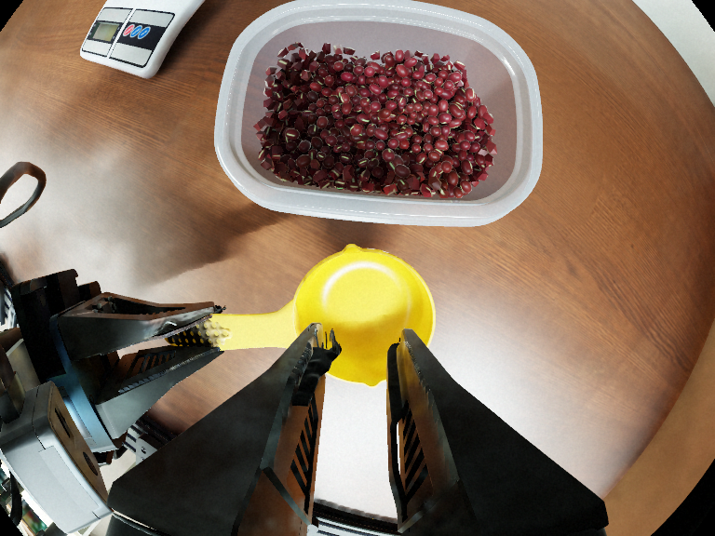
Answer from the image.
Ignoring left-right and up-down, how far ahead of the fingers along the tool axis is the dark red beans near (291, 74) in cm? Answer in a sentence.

The gripper's remaining advance to be level with the dark red beans near (291, 74) is 10.4 cm.

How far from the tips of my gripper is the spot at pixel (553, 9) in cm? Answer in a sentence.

The gap between the jaw tips and the spot at pixel (553, 9) is about 34.3 cm.

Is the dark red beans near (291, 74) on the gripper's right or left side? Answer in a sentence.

The dark red beans near (291, 74) are positioned to the gripper's left.

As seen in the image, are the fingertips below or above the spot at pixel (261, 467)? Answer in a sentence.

In the image, the fingertips are above the spot at pixel (261, 467).

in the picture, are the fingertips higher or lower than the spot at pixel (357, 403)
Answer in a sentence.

The fingertips are higher in the picture.

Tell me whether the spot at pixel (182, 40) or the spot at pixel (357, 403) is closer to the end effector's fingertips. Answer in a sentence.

The fingertips lie closer to one of the spot at pixel (182, 40) and the spot at pixel (357, 403): the spot at pixel (357, 403).

